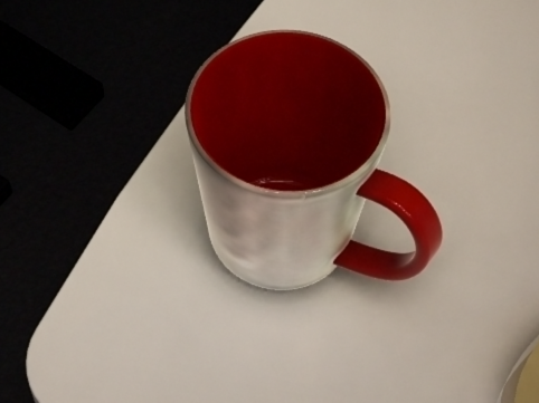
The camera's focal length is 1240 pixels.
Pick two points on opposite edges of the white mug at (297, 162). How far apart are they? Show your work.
Physical span ≈ 8.4 cm
Opposite edges: (199, 184), (385, 144)
Span in pixels = √((385 − 199)² + (184 − 144)²) = 190 px
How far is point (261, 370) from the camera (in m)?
0.592
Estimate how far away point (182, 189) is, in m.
0.653
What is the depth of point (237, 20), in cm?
163.5
